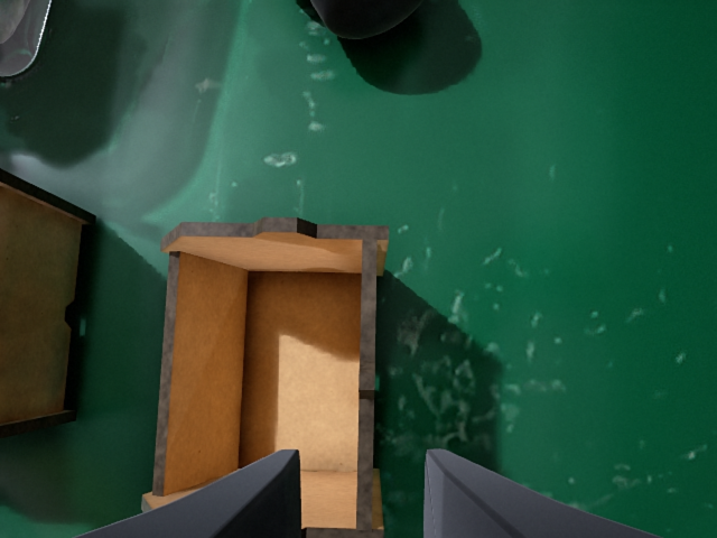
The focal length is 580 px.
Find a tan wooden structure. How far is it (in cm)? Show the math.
Location: (201, 413)
Edge pixels: (194, 485), (210, 260)
Size in the image = √((210 - 194)² + (485 - 260)²) = 226 px
Real size ≈ 5.3 cm
Depth = focal length · real size / size in the image = 580 · 5.3 / 226 = 13.6 cm
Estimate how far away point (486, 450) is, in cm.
16.1
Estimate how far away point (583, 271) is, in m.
0.167
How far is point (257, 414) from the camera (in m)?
0.157
